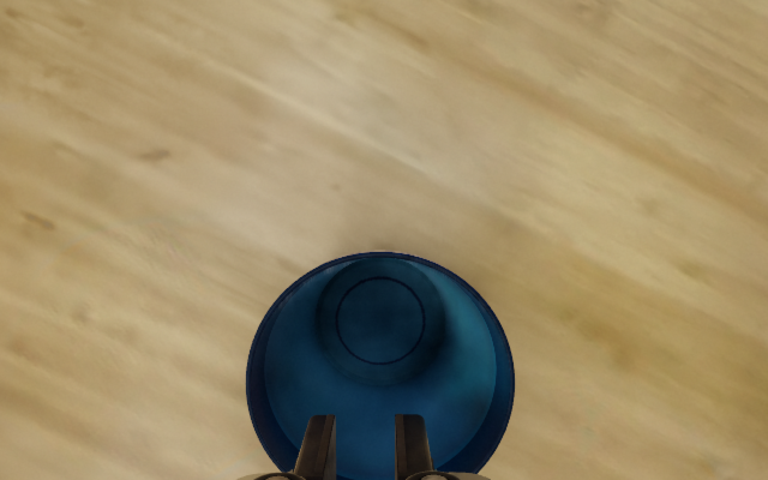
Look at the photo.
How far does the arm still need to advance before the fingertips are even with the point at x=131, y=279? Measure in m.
0.111 m

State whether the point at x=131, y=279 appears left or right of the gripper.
left

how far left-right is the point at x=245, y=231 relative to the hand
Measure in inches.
2.0 in left

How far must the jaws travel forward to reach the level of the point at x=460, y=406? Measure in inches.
2.4 in

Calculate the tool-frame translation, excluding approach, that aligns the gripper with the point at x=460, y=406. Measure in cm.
3.0 cm right; 1.1 cm down

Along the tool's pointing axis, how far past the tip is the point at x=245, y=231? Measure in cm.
11.2 cm

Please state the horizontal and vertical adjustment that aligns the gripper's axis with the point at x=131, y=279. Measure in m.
0.097 m left; 0.024 m up

